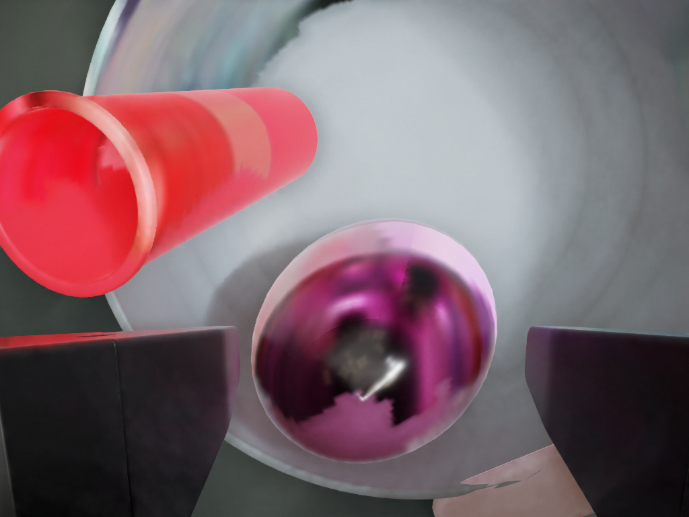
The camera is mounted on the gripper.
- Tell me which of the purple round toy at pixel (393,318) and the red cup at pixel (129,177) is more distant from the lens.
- the red cup
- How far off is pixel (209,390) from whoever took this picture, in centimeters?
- 10.4 centimeters
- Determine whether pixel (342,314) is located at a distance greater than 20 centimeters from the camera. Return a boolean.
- false
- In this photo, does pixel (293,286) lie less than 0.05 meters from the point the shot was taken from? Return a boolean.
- false
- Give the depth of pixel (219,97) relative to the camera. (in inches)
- 4.8 inches
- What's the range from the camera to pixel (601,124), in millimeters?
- 156 millimeters
